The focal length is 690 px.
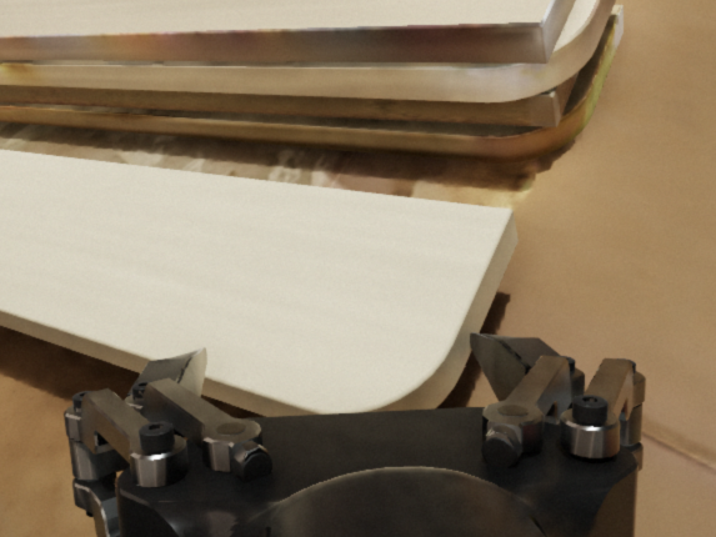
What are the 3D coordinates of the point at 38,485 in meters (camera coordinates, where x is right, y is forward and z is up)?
(-0.141, 0.299, -0.096)

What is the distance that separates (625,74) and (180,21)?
0.23 meters

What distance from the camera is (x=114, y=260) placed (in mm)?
303

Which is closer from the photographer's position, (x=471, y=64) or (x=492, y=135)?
(x=471, y=64)

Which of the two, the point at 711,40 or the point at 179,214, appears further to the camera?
the point at 711,40

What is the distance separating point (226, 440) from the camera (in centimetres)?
12.1

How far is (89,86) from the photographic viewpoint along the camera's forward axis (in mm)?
430

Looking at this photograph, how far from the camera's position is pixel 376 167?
14.19 inches

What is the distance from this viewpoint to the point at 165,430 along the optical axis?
11.8 centimetres

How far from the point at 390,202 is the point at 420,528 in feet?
0.67

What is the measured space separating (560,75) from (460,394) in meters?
0.14

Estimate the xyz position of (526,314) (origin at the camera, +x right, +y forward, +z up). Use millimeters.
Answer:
(66, 279, -18)

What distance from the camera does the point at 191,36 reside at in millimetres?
354

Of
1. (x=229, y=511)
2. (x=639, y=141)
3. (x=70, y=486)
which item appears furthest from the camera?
(x=639, y=141)

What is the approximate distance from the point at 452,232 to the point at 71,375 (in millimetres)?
203

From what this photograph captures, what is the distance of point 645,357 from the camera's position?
25.3cm

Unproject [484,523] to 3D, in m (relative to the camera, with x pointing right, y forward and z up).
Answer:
(0.015, 0.085, -0.031)

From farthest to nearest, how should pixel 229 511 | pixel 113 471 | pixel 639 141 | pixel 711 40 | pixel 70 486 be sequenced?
1. pixel 711 40
2. pixel 639 141
3. pixel 70 486
4. pixel 113 471
5. pixel 229 511

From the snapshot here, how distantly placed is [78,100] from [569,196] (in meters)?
0.33

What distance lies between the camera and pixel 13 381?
345 millimetres

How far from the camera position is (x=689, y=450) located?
23.0 centimetres

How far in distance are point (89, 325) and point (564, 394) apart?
0.20 meters

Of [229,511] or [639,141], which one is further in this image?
[639,141]
